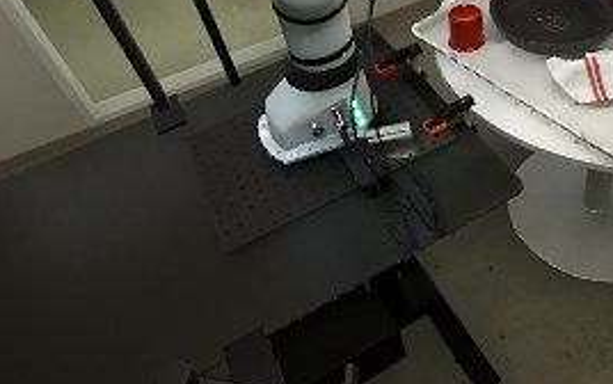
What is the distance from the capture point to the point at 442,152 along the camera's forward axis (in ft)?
3.135

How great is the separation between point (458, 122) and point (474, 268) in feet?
2.750

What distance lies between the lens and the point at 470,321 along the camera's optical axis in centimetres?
161.7

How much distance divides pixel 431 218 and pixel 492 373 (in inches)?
29.03

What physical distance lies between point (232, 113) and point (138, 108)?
61.69 inches

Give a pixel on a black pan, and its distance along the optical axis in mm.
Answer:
[577,5], 1212 mm

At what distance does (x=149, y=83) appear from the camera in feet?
3.779

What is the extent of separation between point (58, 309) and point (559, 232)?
1.362 metres

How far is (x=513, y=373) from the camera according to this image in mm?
1501

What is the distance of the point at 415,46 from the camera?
1088 millimetres

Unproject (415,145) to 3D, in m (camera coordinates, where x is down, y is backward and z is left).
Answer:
(-0.087, -0.967, -0.200)

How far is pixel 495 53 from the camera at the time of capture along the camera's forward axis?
1.191 m

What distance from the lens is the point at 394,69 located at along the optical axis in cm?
110.5

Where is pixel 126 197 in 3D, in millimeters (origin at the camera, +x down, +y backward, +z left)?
(-3, -1094, 312)

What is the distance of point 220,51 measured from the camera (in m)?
1.148
